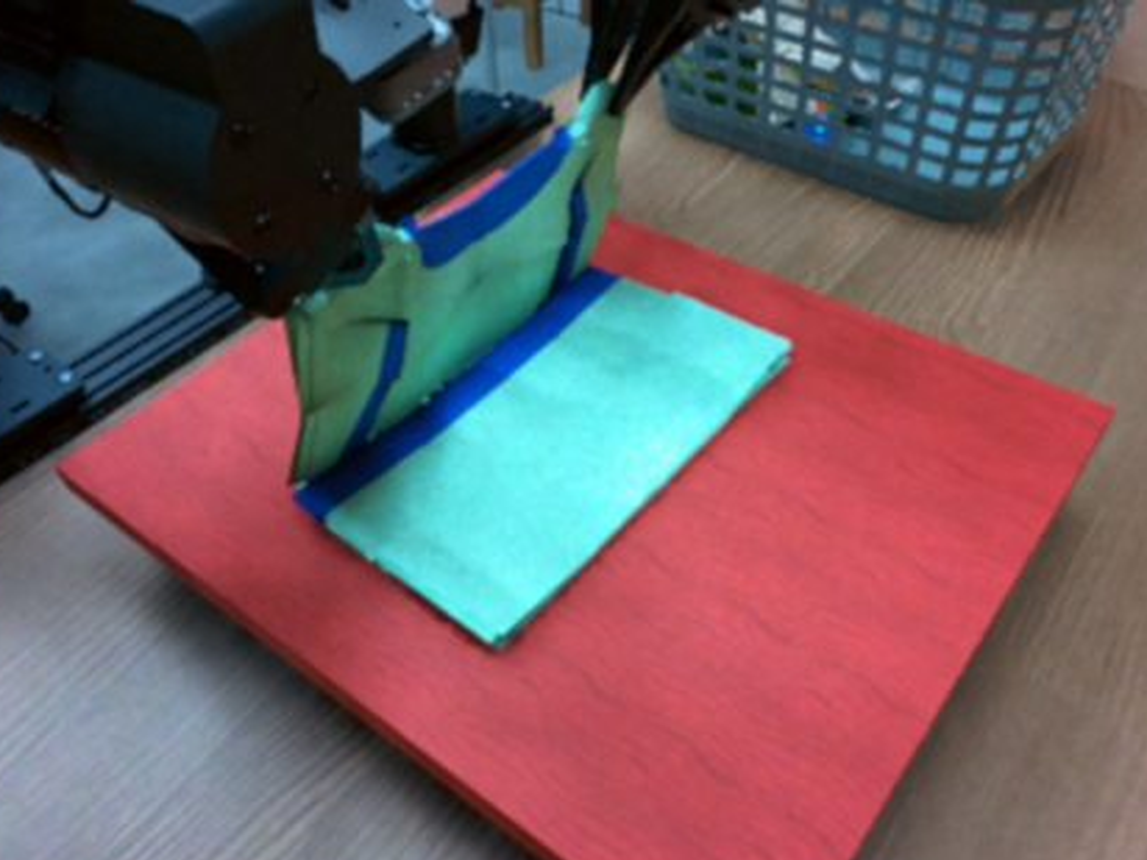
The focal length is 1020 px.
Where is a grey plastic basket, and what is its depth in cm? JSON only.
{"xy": [992, 118], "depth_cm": 80.5}
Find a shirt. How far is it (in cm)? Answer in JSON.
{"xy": [452, 474], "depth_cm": 57.3}
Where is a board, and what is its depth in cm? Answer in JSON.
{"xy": [828, 544], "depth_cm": 54.2}
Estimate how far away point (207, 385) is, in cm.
65.7
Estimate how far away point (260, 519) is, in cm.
57.3
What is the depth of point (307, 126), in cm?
27.0
